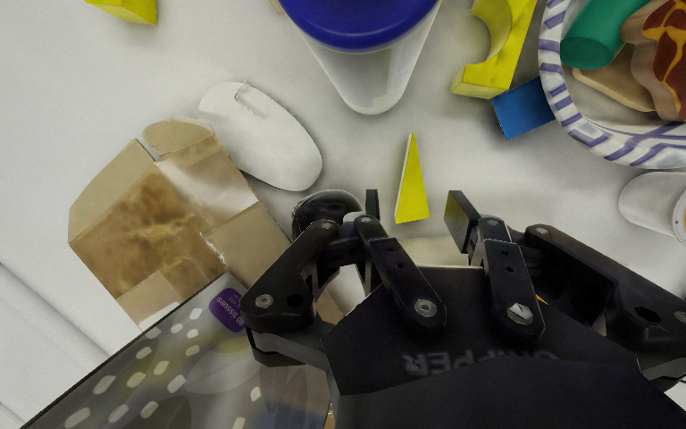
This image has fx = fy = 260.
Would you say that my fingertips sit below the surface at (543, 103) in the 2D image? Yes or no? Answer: Yes.
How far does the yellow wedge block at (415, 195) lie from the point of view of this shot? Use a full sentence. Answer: Seen from the camera, the yellow wedge block at (415, 195) lies at a depth of 18.2 centimeters.
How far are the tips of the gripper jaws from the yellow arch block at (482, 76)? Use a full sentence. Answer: The separation between the fingertips and the yellow arch block at (482, 76) measures 8.7 centimeters.
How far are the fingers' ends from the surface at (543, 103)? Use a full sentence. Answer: From the fingertips, the distance to the surface at (543, 103) comes to 10.6 centimeters.
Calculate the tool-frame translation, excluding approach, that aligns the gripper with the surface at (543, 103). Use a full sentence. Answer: The sideways and vertical offset from the gripper's axis to the surface at (543, 103) is 8.3 centimeters right and 5.5 centimeters up.
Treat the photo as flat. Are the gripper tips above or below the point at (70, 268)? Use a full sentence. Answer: In the photo, the gripper tips are above the point at (70, 268).
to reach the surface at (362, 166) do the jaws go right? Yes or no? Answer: No.
